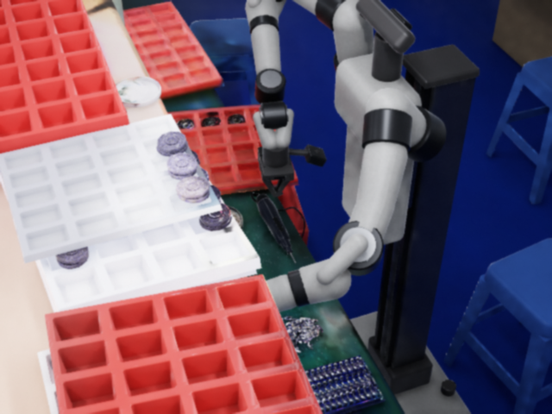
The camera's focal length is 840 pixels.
Can you tell how much farther the camera is from the blue stool @ (x=511, y=279) than from the white round plate @ (x=141, y=97)?
A: 68cm
B: 48cm
=> A
Which is farther out, the spot at pixel (x=251, y=285) or the white compartment tray @ (x=116, y=165)?
A: the spot at pixel (x=251, y=285)
B: the white compartment tray @ (x=116, y=165)
=> B
please estimate depth for the spot at pixel (x=161, y=307)
A: 181cm
B: 113cm
=> B
From where this photo was taken, how far away is the spot at pixel (x=119, y=362)?
A: 181cm
B: 106cm
C: 62cm
D: 37cm
=> B
Which is nearer in depth, the spot at pixel (x=207, y=264) or the spot at pixel (x=141, y=48)?
A: the spot at pixel (x=207, y=264)
B: the spot at pixel (x=141, y=48)
=> A
